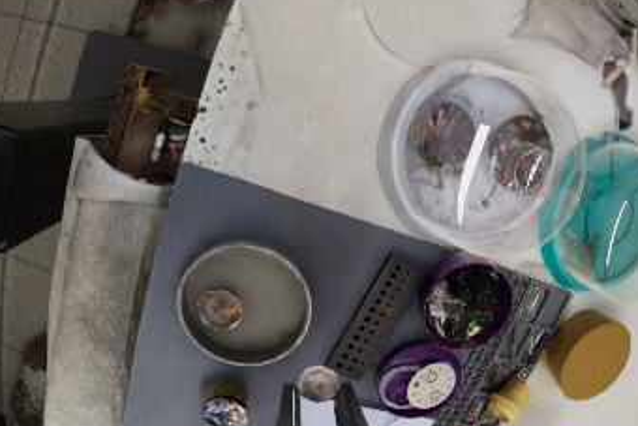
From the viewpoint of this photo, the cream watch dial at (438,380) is 238 mm away.
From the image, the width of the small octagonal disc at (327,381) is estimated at 17 mm.
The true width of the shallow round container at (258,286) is 68 mm.
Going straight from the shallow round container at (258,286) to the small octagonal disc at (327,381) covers 69 mm.
